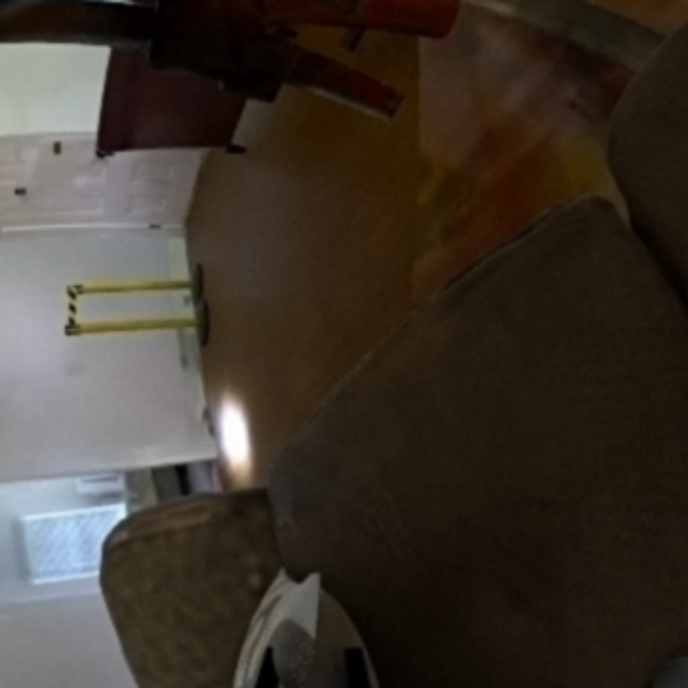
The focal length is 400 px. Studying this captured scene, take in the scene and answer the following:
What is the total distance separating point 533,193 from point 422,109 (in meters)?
0.415

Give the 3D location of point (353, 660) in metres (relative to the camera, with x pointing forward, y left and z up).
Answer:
(0.101, -0.005, -0.105)

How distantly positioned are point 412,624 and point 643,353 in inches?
11.39

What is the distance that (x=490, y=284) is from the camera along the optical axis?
0.237 metres

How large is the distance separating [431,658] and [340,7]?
1.466ft

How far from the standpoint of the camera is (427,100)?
2.898 ft

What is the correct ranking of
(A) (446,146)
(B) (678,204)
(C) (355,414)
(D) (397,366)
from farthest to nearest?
1. (A) (446,146)
2. (C) (355,414)
3. (D) (397,366)
4. (B) (678,204)

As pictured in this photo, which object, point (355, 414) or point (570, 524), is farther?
point (355, 414)

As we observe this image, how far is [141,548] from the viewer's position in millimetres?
440

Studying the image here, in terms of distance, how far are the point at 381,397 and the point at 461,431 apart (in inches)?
3.20

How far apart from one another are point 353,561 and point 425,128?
37.97 inches

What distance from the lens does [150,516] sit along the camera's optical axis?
0.486m

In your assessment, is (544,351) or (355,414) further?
(355,414)

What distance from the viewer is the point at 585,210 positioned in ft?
0.638

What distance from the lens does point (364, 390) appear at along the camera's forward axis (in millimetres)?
335

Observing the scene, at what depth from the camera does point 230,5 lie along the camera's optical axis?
0.108 metres

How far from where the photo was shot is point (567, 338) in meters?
0.192

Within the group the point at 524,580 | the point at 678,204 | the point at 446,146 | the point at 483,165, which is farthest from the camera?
the point at 446,146

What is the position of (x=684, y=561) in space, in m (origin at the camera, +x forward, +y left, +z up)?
(0.125, -0.176, -0.101)

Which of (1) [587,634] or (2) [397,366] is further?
(2) [397,366]

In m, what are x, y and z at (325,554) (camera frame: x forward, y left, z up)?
(0.391, 0.019, -0.231)

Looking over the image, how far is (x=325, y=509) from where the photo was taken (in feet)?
1.275

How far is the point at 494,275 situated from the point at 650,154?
0.127 m
